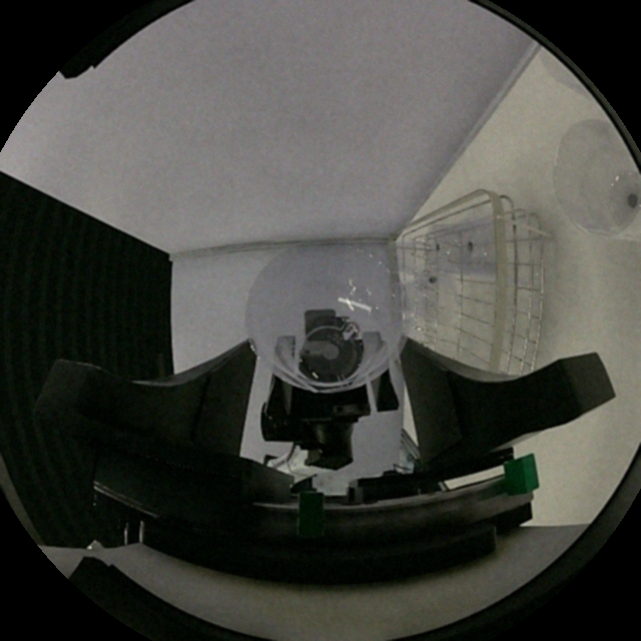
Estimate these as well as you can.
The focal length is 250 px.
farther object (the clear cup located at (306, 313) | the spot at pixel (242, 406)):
the clear cup located at (306, 313)
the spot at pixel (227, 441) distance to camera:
4.0 inches
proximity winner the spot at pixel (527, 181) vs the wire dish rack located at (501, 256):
the wire dish rack located at (501, 256)
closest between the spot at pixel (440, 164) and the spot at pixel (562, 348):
the spot at pixel (562, 348)
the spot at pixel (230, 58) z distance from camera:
6.9 inches
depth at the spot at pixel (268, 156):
16.3 inches
